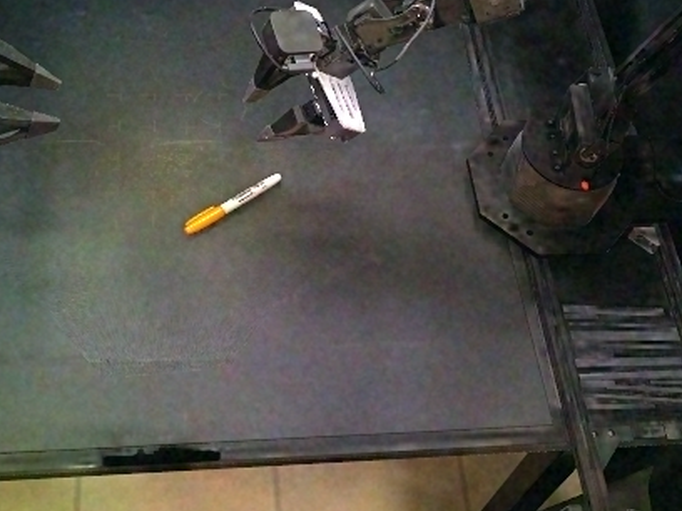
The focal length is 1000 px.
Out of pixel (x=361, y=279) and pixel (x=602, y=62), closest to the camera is pixel (x=361, y=279).
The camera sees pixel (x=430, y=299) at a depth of 1148 mm.
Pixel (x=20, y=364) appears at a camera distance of 1037 mm.
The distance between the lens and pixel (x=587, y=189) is 1138 mm.
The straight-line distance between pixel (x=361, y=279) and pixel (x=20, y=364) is 383 mm.
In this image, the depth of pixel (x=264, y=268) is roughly 1141 mm.
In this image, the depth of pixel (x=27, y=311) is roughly 1071 mm.
